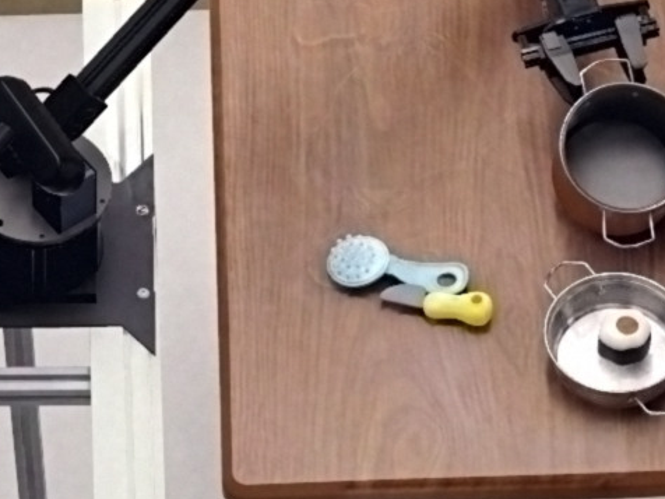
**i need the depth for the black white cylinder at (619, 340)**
Its depth is about 3.47m.

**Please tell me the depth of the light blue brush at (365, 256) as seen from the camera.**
The camera is 3.54m from the light blue brush at (365, 256).

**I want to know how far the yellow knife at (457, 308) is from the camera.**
I'd say 3.52m.

